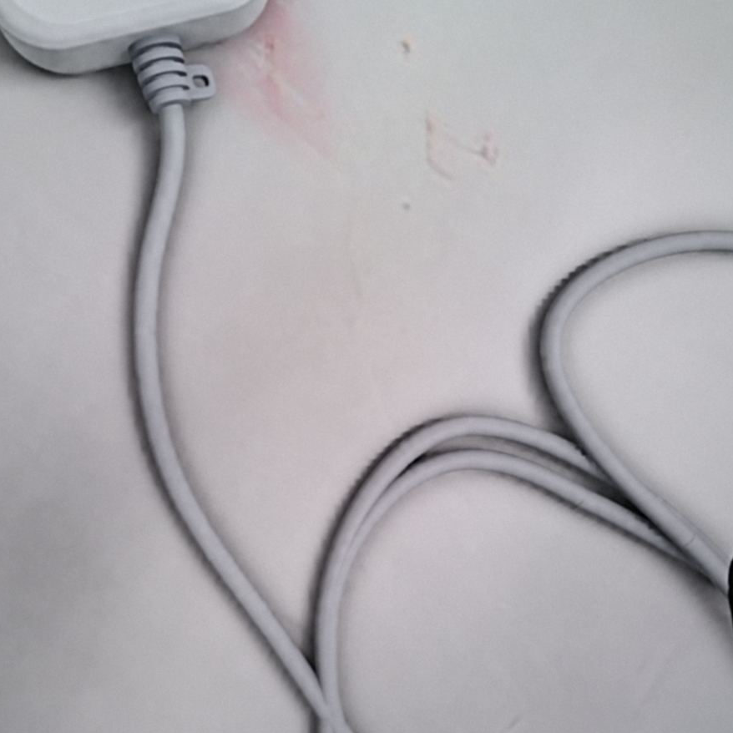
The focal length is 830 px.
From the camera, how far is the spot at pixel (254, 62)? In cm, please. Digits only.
23.1
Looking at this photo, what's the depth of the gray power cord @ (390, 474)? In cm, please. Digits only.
23.3
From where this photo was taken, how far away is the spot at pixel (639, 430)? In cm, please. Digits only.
25.2
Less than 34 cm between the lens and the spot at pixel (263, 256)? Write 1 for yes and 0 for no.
1
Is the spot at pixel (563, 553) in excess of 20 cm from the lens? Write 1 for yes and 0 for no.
1
